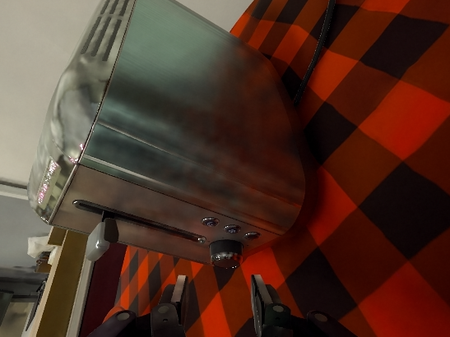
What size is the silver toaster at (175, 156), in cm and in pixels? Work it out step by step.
True size ~ 17.7 cm
Edges: (56, 84), (300, 231)
Size in the image = sqrt((300 - 56)**2 + (231 - 84)**2) = 285 px
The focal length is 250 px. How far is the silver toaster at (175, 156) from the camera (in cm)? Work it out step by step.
Depth = focal length * true size / size in the image = 250 * 17.7 / 285 = 15.5 cm
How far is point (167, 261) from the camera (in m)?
0.364
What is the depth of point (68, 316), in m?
0.770
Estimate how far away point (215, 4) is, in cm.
47.8
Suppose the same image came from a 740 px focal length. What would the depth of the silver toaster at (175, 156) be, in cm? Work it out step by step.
Depth = focal length * true size / size in the image = 740 * 17.7 / 285 = 46.0 cm
